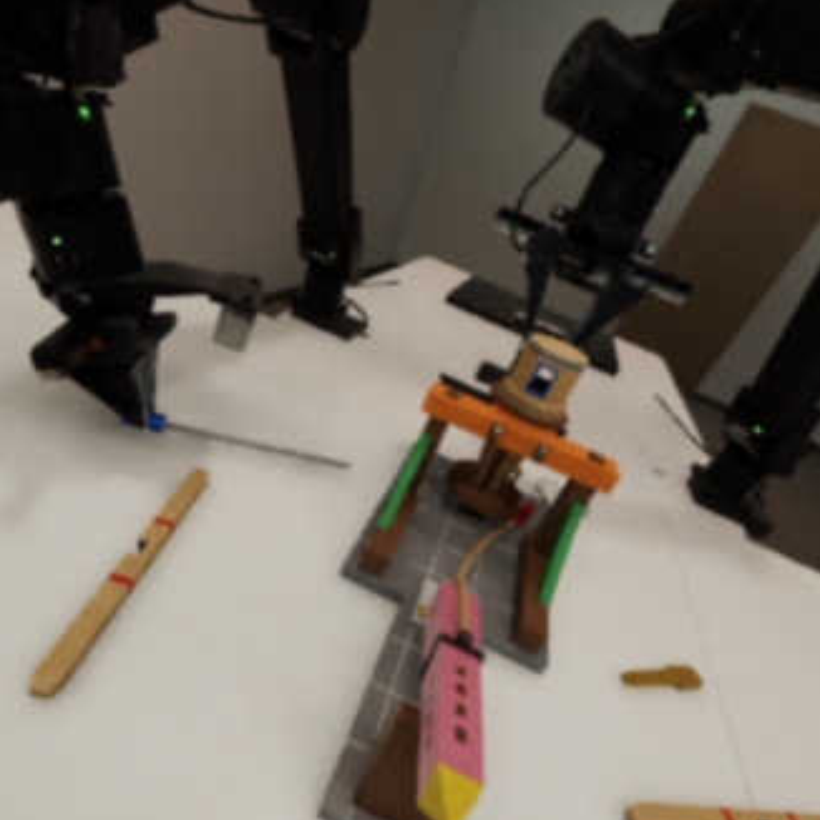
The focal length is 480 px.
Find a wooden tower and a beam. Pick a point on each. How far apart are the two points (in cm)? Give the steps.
Wooden tower: pixel (539, 350), depth ≈ 32.5 cm
Beam: pixel (524, 433), depth ≈ 32.4 cm
Difference in the image plane ≈ 5.7 cm
Depth difference = 32.5 - 32.4 = 0.1 cm
Total distance = √(difference in the image plane² + depth difference²) = √(5.7² + 0.1²) = 5.7 cm
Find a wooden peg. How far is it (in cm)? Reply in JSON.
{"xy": [682, 672], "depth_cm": 34.2}
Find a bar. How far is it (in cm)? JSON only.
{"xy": [667, 818], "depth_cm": 24.6}
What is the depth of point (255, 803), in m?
0.203
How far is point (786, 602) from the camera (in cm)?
48.4
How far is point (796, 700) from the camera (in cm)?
36.8
